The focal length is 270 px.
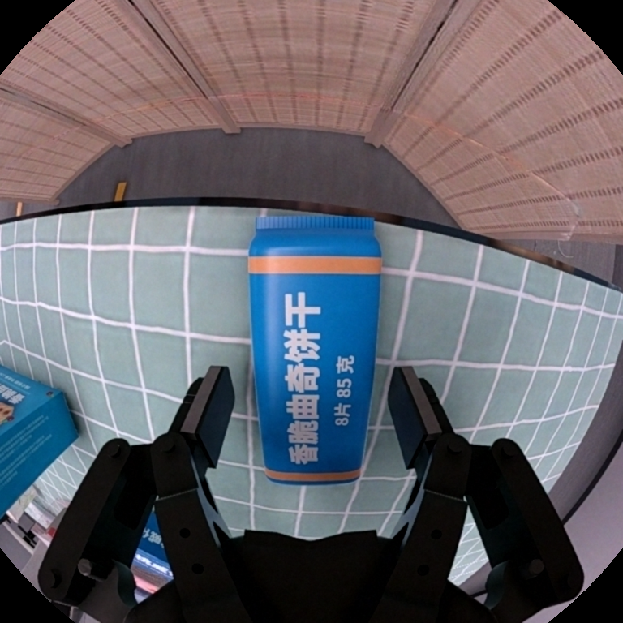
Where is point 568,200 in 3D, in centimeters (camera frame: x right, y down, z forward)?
(48.7, -21.0, 31.3)

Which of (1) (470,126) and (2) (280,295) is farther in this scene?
(1) (470,126)

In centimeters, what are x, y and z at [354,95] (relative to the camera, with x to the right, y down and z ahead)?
(10.5, -53.2, 50.9)

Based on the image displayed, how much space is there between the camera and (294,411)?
110mm

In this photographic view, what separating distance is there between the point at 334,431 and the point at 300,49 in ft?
2.020

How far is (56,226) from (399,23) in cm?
53.0

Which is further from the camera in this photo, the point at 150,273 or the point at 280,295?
the point at 150,273

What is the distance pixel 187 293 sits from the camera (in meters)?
0.135

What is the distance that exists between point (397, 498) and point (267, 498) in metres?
0.103

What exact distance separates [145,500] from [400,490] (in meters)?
0.180

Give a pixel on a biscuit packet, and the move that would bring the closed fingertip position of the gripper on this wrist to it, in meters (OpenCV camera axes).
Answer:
[302, 354], offset (-0.003, -0.013, -0.006)

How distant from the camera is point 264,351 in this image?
0.342 ft

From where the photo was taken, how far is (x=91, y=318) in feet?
0.457

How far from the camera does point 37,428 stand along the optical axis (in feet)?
0.384

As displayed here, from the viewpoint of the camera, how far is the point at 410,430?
0.272 feet

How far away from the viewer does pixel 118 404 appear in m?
0.156

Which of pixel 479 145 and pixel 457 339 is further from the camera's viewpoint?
pixel 479 145

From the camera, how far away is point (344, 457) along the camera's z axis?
0.117 m
